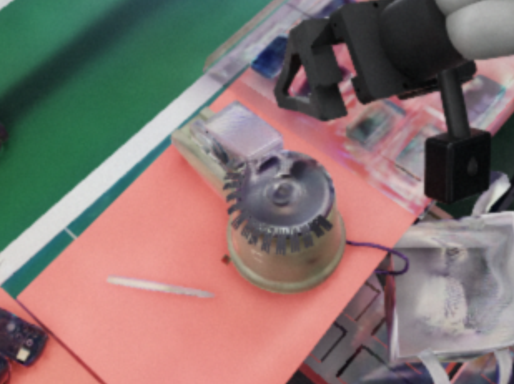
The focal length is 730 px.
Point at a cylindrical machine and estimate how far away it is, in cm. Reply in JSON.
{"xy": [288, 187], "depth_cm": 80.0}
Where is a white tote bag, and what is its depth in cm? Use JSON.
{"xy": [471, 311], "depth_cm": 118.1}
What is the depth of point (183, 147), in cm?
90.1
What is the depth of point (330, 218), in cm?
78.9
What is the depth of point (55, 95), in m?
1.078
